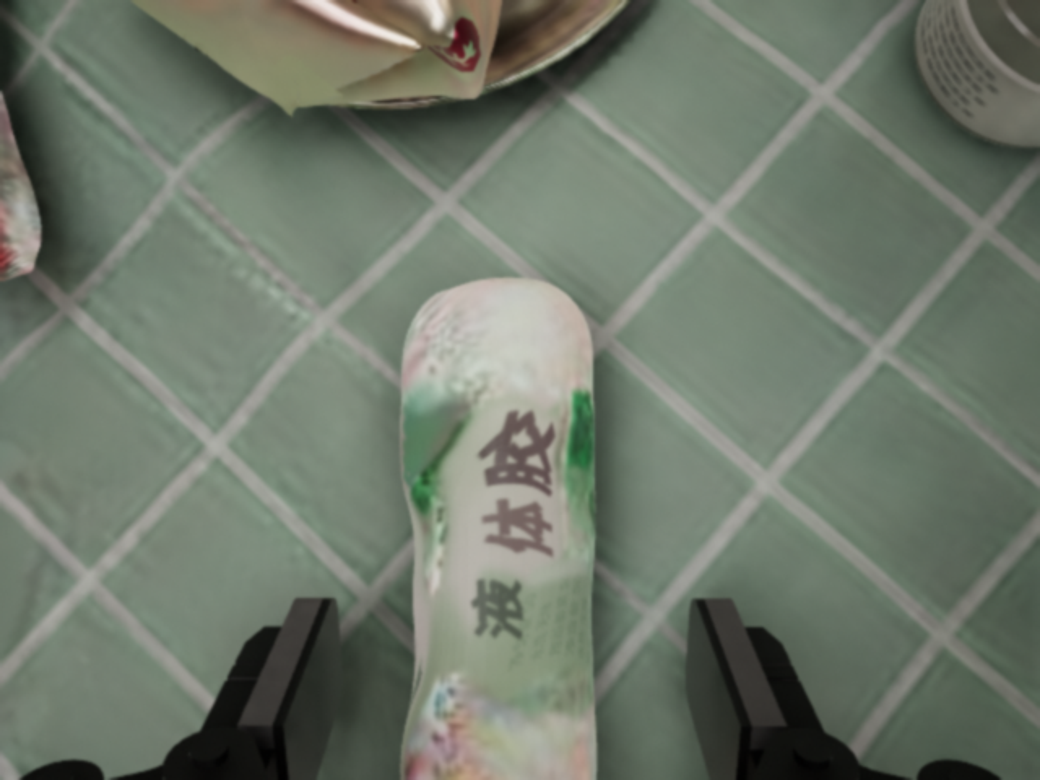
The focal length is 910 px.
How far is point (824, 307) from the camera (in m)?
0.20
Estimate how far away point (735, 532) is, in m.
0.19
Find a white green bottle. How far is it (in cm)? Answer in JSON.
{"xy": [483, 590], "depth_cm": 15.7}
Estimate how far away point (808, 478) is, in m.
0.20
